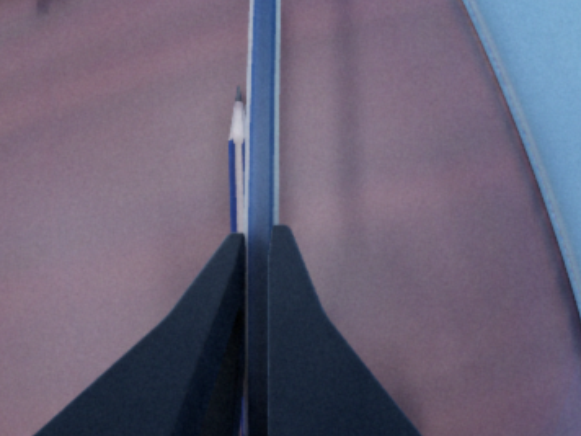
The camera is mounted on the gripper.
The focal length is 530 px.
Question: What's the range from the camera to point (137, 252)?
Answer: roughly 0.163 metres

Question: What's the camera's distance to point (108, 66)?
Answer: roughly 0.172 metres

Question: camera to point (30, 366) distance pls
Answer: roughly 0.159 metres

